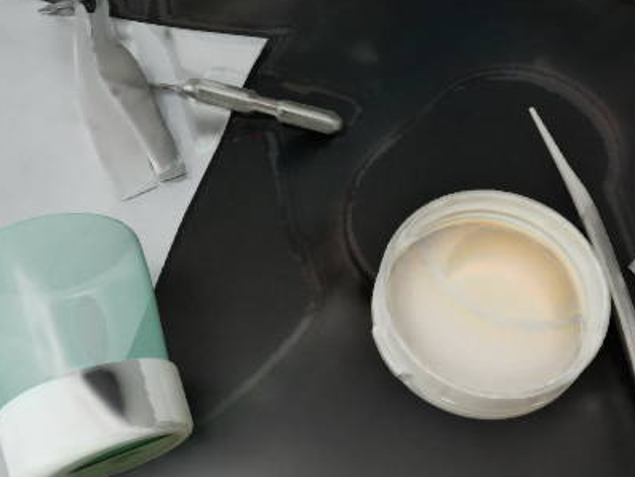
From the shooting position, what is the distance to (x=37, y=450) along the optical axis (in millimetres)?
122

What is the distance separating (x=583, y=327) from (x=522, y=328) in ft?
0.050

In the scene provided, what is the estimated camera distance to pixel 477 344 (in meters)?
0.166

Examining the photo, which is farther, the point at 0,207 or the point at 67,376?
the point at 0,207

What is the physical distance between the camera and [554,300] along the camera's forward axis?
17.2 cm

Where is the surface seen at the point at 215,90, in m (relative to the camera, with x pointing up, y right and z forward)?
(0.044, -0.031, 0.200)

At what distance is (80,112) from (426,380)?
134 mm

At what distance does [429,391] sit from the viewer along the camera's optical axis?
155 mm

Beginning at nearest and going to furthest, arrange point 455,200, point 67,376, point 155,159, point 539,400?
point 67,376 < point 539,400 < point 455,200 < point 155,159

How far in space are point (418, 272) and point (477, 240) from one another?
20 millimetres

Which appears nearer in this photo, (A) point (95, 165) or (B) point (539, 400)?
(B) point (539, 400)

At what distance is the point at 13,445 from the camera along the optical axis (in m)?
0.125

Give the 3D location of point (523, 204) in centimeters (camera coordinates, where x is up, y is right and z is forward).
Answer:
(0.9, 5.4, 17.1)

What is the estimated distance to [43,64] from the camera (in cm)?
21.5

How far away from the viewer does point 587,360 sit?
0.148m

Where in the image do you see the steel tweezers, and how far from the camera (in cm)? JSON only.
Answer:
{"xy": [123, 108], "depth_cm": 19.8}

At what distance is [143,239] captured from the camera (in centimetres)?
18.4

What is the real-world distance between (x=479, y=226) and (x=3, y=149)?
0.468 ft
